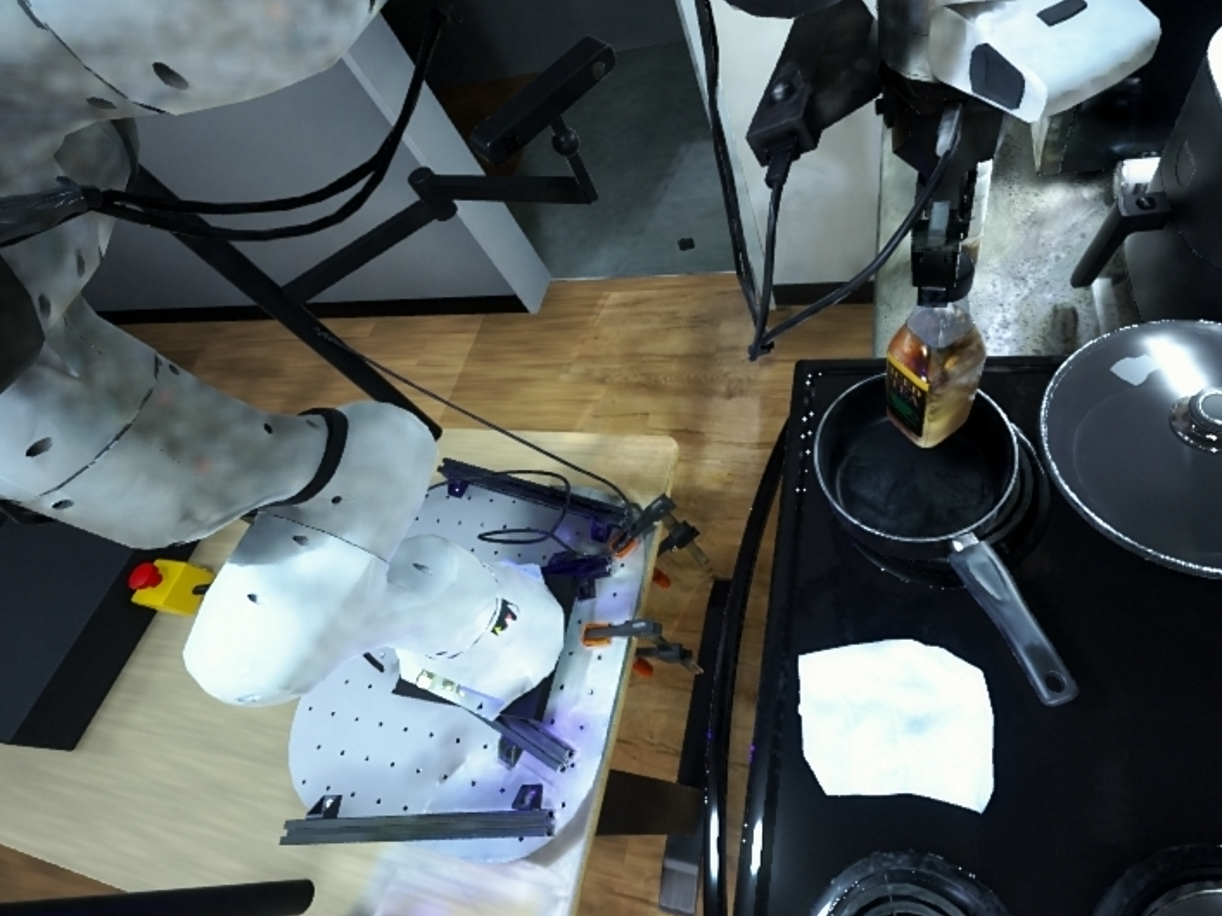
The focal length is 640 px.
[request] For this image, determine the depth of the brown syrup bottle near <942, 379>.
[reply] About 523 millimeters.
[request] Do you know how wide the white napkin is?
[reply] About 168 millimeters.
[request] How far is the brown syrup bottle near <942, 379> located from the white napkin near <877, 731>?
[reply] About 337 millimeters.
